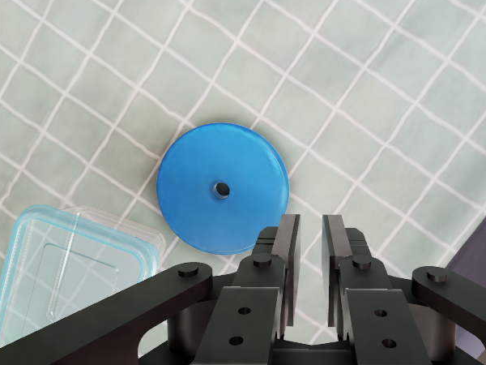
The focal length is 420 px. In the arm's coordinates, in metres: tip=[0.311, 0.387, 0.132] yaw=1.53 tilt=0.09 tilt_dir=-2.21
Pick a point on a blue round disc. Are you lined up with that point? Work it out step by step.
Blue round disc: pixel (208, 230)
Where the gripper would land: (328, 157)
Offset right in the image ≈ -0.096 m
Offset up in the image ≈ -0.061 m
Image right, in the arm's axes = (cos(yaw), sin(yaw)) = (cos(1.53), sin(1.53)) = (0.041, 0.999)
Image up, in the arm's axes = (-sin(yaw), cos(yaw)) = (-0.999, 0.041)
Move = offset right * image right + offset up * image up = -0.096 * (0.041, 0.999) + (-0.061) * (-0.999, 0.041) = (0.057, -0.098) m
Goal = tip + move = (0.311, 0.387) + (0.057, -0.098) = (0.368, 0.289) m
Distance to move = sqrt(0.057^2 + (-0.098)^2) = 0.113 m
Lined up (within 0.02 m)? 0.113 >= 0.02, so no
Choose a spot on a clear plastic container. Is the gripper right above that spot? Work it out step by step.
Clear plastic container: pixel (104, 217)
Where the gripper would land: (328, 157)
Offset right in the image ≈ -0.180 m
Offset up in the image ≈ -0.051 m
Image right, in the arm's axes = (cos(yaw), sin(yaw)) = (cos(1.53), sin(1.53)) = (0.041, 0.999)
Image up, in the arm's axes = (-sin(yaw), cos(yaw)) = (-0.999, 0.041)
Move = offset right * image right + offset up * image up = -0.180 * (0.041, 0.999) + (-0.051) * (-0.999, 0.041) = (0.044, -0.182) m
Goal = tip + move = (0.311, 0.387) + (0.044, -0.182) = (0.355, 0.205) m
Distance to move = sqrt(0.044^2 + (-0.182)^2) = 0.187 m
Lined up (within 0.02 m)? 0.187 >= 0.02, so no
